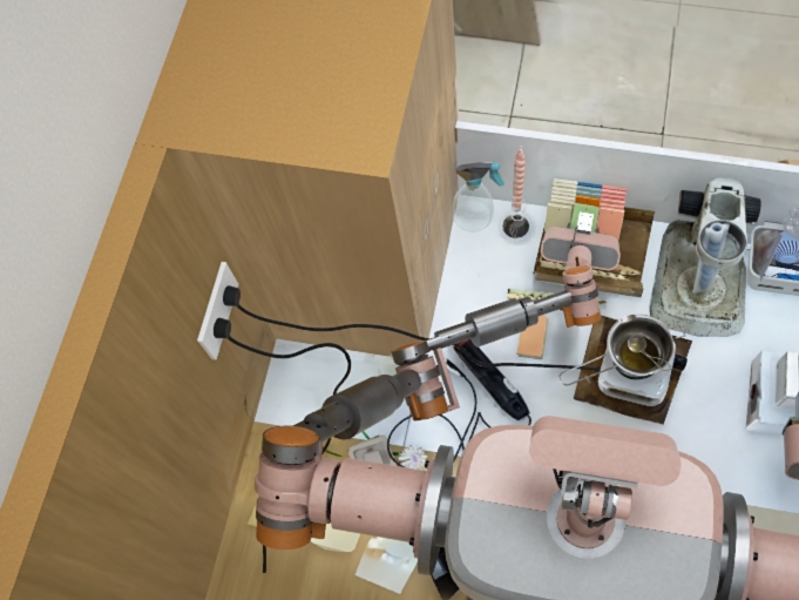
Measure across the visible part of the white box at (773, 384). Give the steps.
True size ≈ 15.7 cm
Opposite edges: (769, 433), (776, 352)
Size in the image = √((776 - 769)² + (433 - 352)²) = 81 px
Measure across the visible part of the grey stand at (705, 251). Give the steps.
True size ≈ 32.1 cm
Opposite edges: (693, 335), (716, 178)
Size in the image = √((716 - 693)² + (335 - 178)²) = 159 px
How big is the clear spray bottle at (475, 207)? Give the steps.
True size ≈ 8.7 cm
Opposite edges: (452, 207), (493, 207)
Size in the image = 493 - 452 = 41 px
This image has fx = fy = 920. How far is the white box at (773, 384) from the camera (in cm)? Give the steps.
Distance = focal length × true size / size in the image = 920 × 15.7 / 81 = 178.3 cm
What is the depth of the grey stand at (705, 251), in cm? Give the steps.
Distance = focal length × true size / size in the image = 920 × 32.1 / 159 = 185.7 cm
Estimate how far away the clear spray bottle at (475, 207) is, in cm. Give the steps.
Distance = focal length × true size / size in the image = 920 × 8.7 / 41 = 195.2 cm
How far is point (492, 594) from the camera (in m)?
1.062
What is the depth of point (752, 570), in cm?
110.5
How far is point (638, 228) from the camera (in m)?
1.955
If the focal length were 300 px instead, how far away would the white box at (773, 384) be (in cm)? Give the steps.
Distance = focal length × true size / size in the image = 300 × 15.7 / 81 = 58.1 cm
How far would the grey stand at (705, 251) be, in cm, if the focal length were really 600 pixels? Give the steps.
Distance = focal length × true size / size in the image = 600 × 32.1 / 159 = 121.1 cm
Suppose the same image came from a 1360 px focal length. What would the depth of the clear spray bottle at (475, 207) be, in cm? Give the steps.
Distance = focal length × true size / size in the image = 1360 × 8.7 / 41 = 288.6 cm
